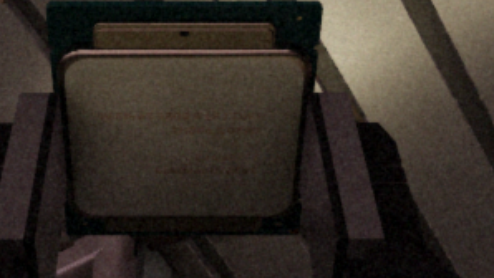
The real width of the cpu is roughly 4.2 centimeters.
